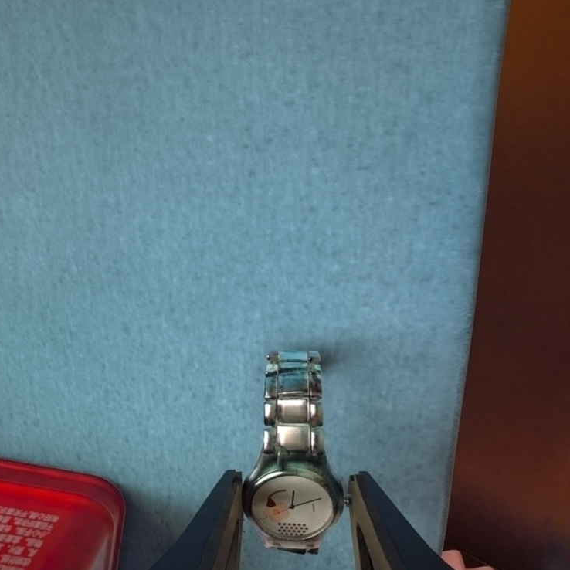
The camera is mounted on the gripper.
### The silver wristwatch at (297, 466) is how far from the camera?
It's about 3.9 inches away.

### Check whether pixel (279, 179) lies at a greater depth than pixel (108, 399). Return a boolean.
false

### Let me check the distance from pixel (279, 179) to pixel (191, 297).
Straight line: 2.1 inches.

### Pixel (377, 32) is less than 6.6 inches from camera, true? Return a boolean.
true

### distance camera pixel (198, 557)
It's 2.7 inches away.

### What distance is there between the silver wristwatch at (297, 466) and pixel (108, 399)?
approx 3.5 inches

